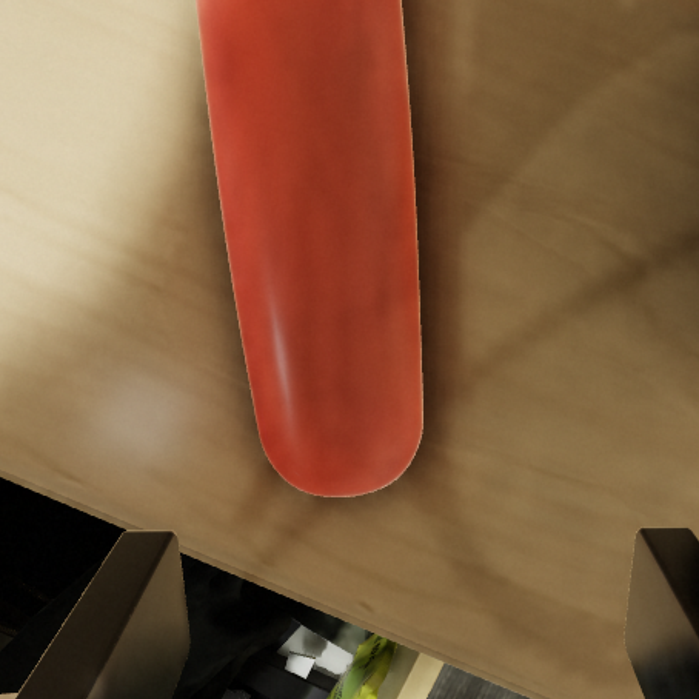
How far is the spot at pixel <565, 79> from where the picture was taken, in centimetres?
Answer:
Looks like 15.1 centimetres.
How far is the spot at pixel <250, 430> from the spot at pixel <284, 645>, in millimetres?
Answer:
roughly 269 millimetres
